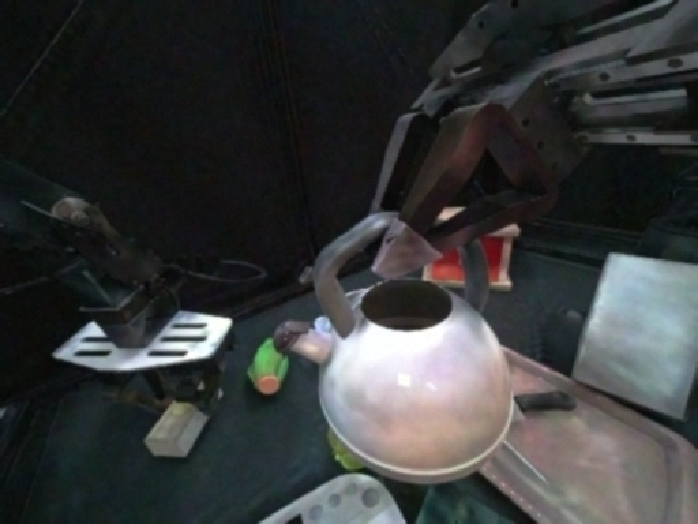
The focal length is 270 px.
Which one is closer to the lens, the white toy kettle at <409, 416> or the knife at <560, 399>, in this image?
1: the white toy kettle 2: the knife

1

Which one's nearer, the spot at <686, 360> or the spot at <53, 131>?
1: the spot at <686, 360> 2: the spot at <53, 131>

1

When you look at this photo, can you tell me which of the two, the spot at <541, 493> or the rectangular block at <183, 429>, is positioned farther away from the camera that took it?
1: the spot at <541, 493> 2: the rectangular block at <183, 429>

2

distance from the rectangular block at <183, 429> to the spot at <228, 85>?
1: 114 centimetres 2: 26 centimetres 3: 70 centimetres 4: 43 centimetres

4

